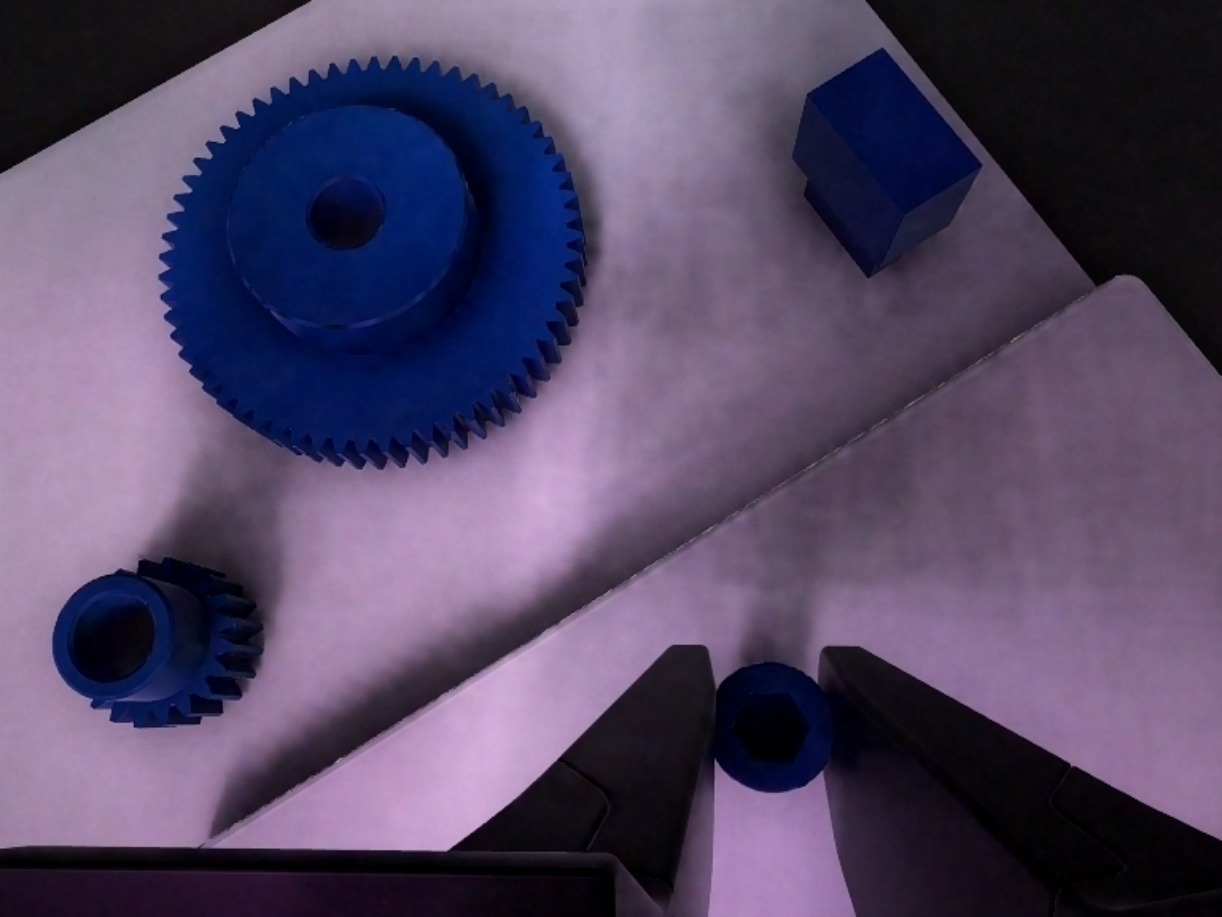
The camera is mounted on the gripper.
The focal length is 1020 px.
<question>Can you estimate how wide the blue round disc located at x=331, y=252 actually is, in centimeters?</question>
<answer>I'd put it at 6.2 centimeters.</answer>
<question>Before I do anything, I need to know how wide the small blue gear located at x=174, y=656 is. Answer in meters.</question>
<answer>Somewhere near 0.025 meters.</answer>
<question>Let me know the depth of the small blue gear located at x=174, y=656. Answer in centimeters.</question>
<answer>Somewhere near 12.6 centimeters.</answer>
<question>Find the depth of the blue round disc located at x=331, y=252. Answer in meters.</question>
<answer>0.136 meters or so.</answer>
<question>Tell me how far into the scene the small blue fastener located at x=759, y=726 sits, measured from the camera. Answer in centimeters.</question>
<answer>It's roughly 10.5 centimeters from the lens.</answer>
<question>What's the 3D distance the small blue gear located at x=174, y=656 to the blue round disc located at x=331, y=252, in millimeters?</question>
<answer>About 56 millimeters, straight-line.</answer>
